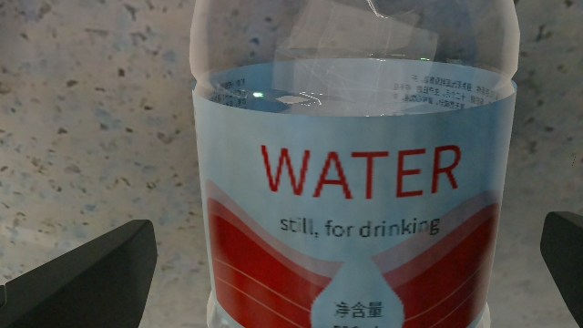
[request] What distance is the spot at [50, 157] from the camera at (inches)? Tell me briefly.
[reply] The spot at [50, 157] sits 5.6 inches from the camera.
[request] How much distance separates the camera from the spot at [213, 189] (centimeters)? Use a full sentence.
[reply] From where the picture was taken, the spot at [213, 189] is about 8.9 centimeters away.
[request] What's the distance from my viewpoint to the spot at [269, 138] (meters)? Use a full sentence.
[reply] The distance from the camera to the spot at [269, 138] is 0.075 meters.
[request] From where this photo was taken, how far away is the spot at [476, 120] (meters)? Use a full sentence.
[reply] The spot at [476, 120] appears at a camera distance of 0.075 meters.
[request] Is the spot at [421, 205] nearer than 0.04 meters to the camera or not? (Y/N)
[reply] N
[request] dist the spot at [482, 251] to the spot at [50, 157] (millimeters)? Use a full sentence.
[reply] The direct distance between the spot at [482, 251] and the spot at [50, 157] works out to 123 millimeters.
